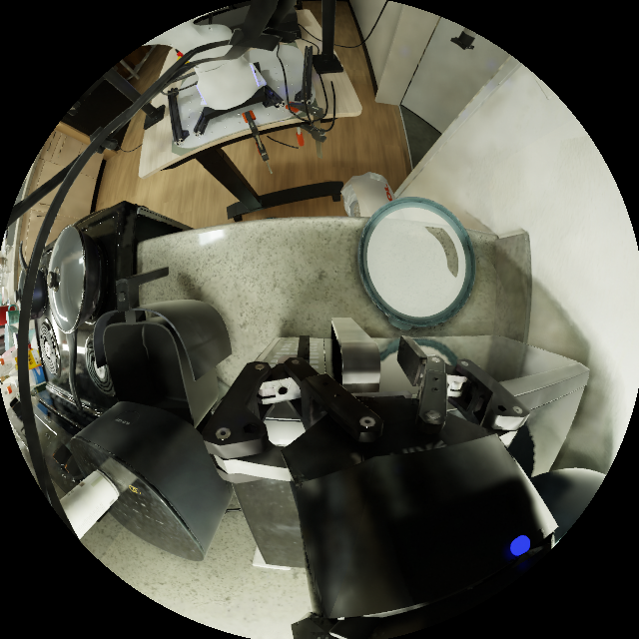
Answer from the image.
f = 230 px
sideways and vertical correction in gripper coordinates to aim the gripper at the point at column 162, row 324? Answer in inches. Shift 10.1 inches to the left and 0.9 inches down.
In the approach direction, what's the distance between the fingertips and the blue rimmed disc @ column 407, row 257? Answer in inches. Looks like 10.2 inches.
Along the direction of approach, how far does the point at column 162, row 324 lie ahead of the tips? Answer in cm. 11.0 centimetres along the approach axis.
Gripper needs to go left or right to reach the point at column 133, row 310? Left, judging by the image.
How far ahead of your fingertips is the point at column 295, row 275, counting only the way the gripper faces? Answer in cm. Still 26.1 centimetres.
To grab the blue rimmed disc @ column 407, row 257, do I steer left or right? I'm going with right.
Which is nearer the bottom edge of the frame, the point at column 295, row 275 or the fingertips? The fingertips are nearer the bottom of the frame than the point at column 295, row 275.
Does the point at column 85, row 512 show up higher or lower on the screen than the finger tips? In the image, the point at column 85, row 512 appears lower than the finger tips.
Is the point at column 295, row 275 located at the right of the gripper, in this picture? no
